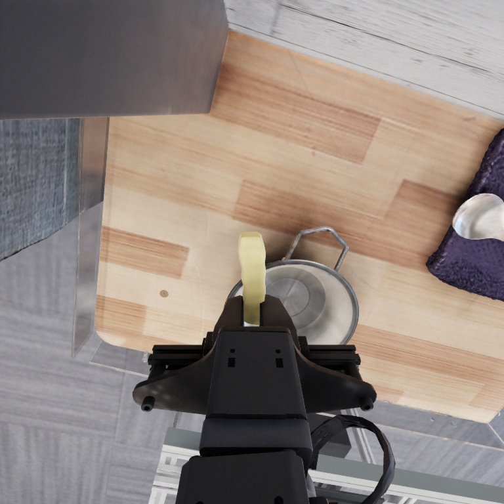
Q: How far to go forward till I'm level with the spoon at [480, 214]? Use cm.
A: 3.9
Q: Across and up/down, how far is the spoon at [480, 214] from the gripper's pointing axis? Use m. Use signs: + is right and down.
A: [0.152, -0.050]
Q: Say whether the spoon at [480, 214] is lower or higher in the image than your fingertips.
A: higher
